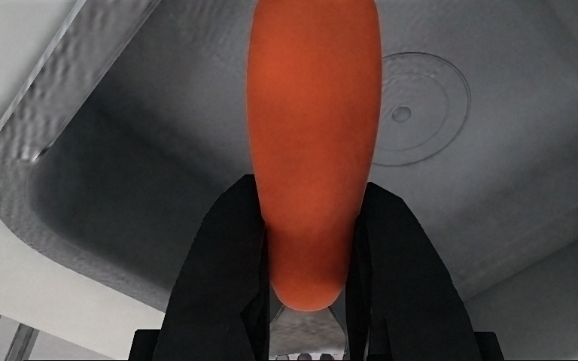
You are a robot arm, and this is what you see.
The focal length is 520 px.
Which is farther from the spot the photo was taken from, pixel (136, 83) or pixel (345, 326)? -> pixel (345, 326)
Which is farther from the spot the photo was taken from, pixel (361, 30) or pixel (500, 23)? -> pixel (500, 23)
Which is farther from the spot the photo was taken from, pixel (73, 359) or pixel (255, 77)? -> pixel (73, 359)
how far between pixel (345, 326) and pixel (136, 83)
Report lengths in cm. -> 14.4 centimeters
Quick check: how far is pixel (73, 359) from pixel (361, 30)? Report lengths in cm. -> 161.7 centimeters
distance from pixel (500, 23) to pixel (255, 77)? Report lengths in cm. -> 14.5 centimeters
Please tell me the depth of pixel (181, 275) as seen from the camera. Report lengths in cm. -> 9.1 centimeters
